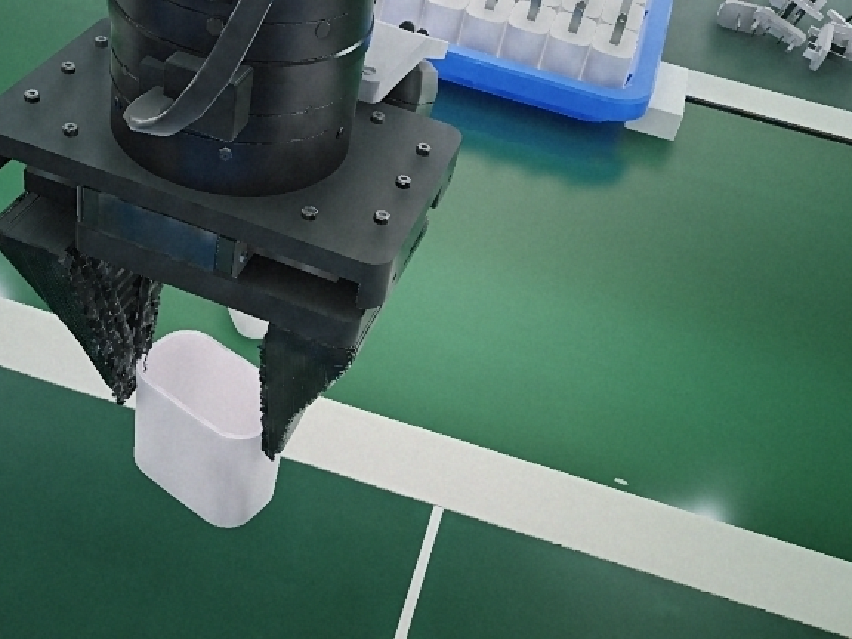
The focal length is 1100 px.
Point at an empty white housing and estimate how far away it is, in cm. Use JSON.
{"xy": [181, 392], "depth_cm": 35.7}
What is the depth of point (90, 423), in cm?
45.0
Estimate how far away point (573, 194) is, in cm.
64.9
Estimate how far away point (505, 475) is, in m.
0.462
